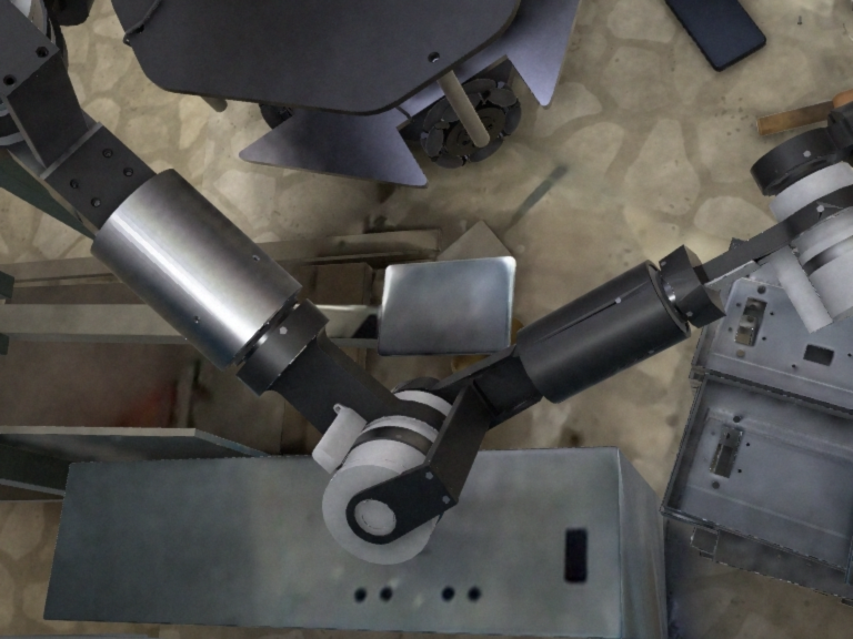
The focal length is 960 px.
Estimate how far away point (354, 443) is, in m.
0.676
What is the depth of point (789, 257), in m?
0.636
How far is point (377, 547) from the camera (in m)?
0.653
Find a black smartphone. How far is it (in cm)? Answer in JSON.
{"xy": [736, 34], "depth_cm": 122.6}
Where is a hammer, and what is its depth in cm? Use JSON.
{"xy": [823, 109], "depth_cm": 114.4}
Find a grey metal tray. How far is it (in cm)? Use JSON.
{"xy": [811, 463], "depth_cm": 89.7}
